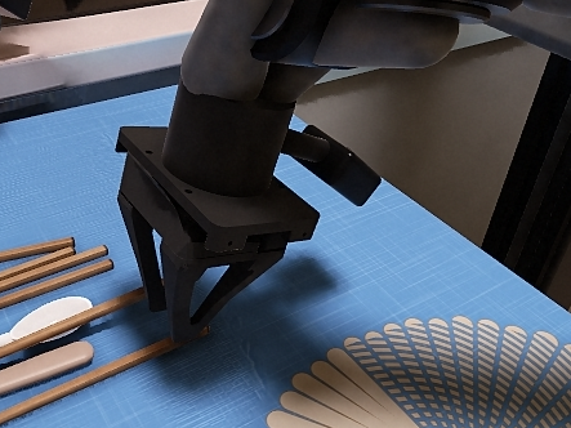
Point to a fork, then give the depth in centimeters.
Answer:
(50, 366), 35.2 centimeters

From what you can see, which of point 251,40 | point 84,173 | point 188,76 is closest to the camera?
point 251,40

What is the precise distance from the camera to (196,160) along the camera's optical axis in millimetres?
286

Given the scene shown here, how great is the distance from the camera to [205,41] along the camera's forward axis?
25.4 cm

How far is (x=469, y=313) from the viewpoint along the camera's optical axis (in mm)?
431

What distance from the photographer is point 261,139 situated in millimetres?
285

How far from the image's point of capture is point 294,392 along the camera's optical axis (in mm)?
366

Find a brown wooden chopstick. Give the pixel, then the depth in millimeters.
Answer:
[35, 405], 335 millimeters

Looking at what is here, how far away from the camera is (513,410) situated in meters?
0.371

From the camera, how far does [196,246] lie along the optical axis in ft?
0.939

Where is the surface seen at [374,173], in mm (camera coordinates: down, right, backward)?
(-24, 51, -368)

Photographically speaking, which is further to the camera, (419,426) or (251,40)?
(419,426)

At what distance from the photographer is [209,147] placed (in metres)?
0.282

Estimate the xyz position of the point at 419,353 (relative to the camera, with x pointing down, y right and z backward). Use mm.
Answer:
(87, 83, -399)

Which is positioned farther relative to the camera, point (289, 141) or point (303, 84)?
point (289, 141)

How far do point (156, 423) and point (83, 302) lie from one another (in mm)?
96

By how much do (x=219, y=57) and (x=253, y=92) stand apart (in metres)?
0.029

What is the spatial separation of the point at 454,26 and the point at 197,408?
0.802 ft

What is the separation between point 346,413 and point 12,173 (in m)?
0.342
